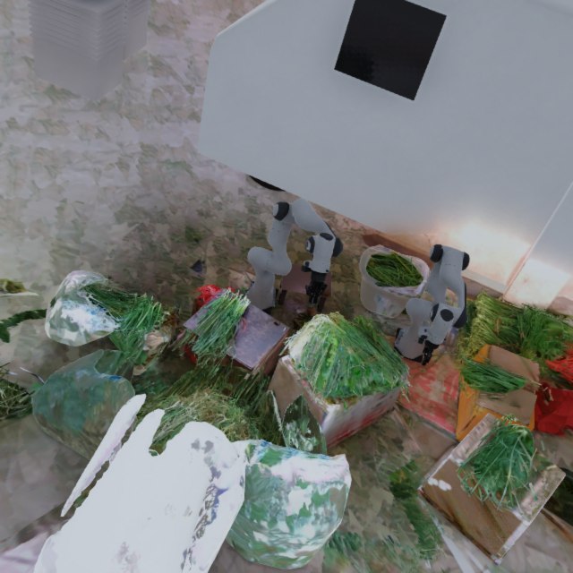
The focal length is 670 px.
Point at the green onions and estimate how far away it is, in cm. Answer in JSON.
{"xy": [510, 446], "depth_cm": 312.0}
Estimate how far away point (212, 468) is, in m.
2.621
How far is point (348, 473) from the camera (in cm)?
271.3
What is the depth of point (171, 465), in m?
2.573
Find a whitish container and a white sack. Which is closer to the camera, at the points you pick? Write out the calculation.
Whitish container: at (379, 294), depth ≈ 399.1 cm
White sack: at (173, 500), depth ≈ 252.8 cm
Compare the depths: 252.8 < 399.1
Answer: white sack
